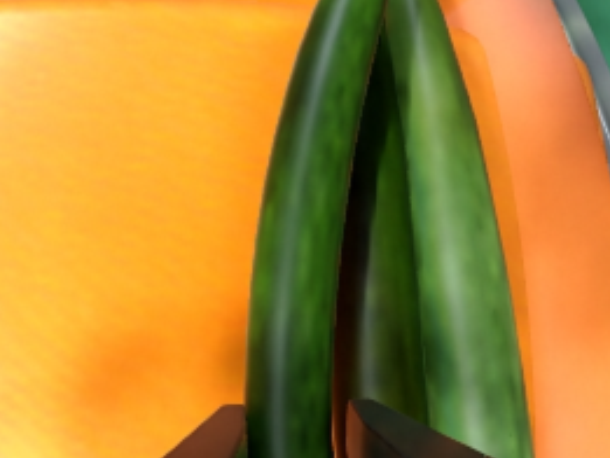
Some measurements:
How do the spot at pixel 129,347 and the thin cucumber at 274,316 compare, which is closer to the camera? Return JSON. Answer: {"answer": "thin cucumber at 274,316"}
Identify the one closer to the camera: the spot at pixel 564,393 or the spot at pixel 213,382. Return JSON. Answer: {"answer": "spot at pixel 213,382"}
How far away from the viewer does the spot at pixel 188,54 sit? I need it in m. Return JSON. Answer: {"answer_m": 0.142}
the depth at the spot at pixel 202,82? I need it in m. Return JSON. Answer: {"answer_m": 0.142}
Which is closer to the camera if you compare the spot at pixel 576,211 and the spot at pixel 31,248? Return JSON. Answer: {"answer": "spot at pixel 31,248"}
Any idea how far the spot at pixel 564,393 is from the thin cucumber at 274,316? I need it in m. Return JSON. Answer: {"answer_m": 0.091}
